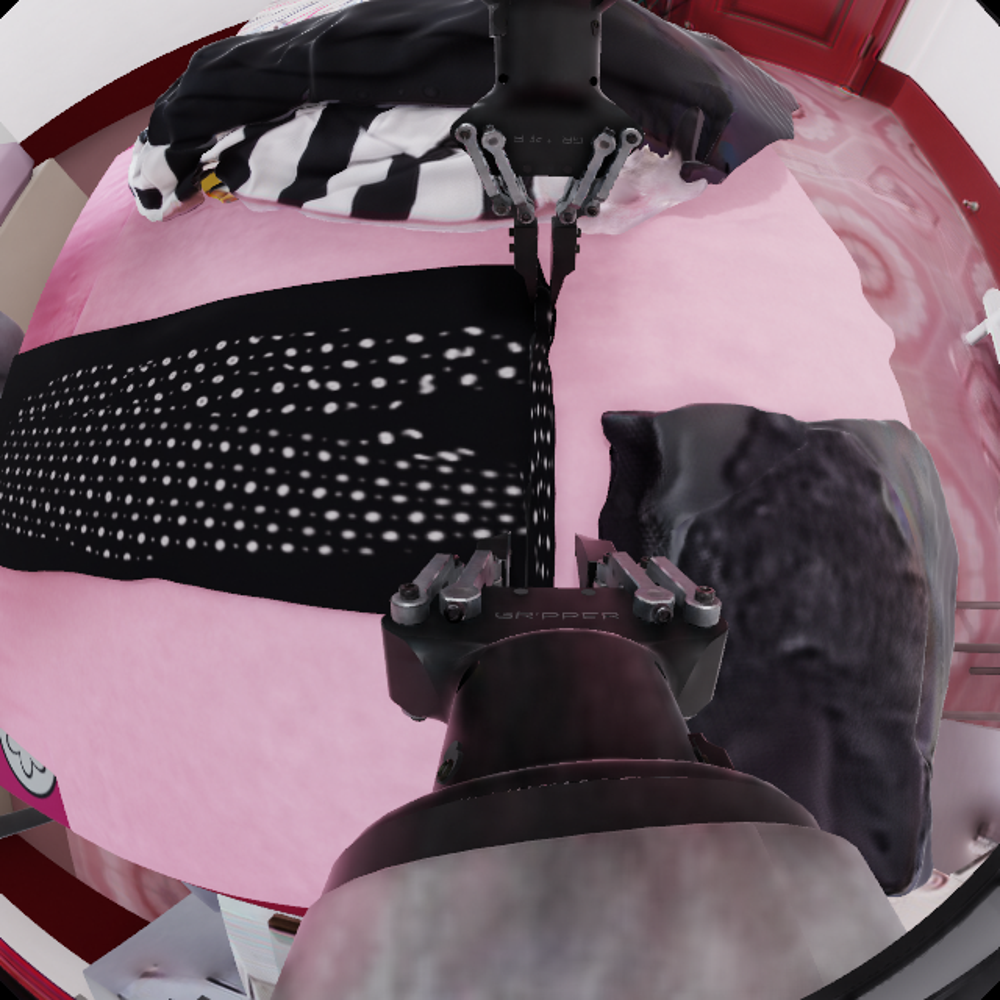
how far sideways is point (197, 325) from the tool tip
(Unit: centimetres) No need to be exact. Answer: Left: 25 cm
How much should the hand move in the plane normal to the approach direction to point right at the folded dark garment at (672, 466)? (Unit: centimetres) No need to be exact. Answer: Right: 7 cm / up: 4 cm
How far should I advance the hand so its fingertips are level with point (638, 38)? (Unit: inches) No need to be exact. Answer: 2 in
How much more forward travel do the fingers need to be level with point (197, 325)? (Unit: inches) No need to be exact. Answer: 3 in
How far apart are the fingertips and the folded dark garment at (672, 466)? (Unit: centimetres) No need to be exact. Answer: 8 cm
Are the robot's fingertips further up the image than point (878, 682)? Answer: Yes
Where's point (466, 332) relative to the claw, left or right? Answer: Left
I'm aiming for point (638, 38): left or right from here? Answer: Right
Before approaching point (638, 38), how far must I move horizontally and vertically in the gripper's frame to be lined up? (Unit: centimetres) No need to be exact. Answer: Right: 7 cm / up: 33 cm
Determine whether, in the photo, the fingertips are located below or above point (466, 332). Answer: Below
